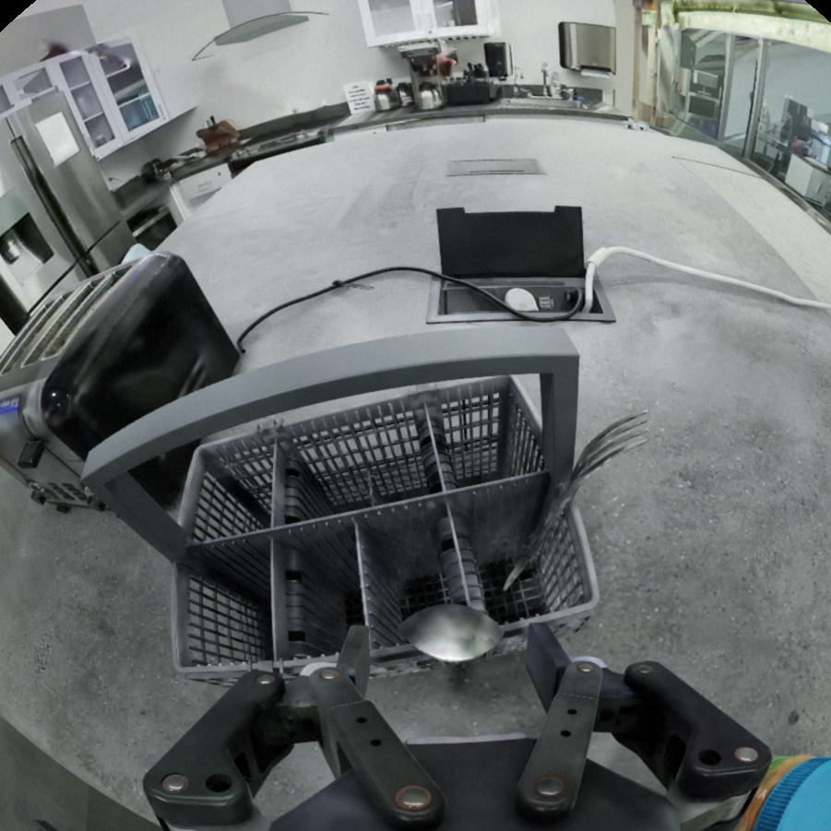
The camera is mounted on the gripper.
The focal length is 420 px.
in-plane offset from the tool axis to the spot at pixel (719, 500): right 25.3 centimetres, then up 3.4 centimetres
wrist-cam fingertip alignment to the fork: right 6.1 centimetres, then up 7.8 centimetres
Own-frame vertical TCP shift toward the grey cutlery basket at (447, 525): up
delta to the spot at pixel (825, 488) (gripper frame): right 40.0 centimetres, then up 4.4 centimetres, then forward 12.6 centimetres
the spot at pixel (753, 687) alignment move from the gripper's centerline: right 24.3 centimetres, then down 9.8 centimetres
gripper approach offset of the spot at pixel (753, 687): 4.8 centimetres
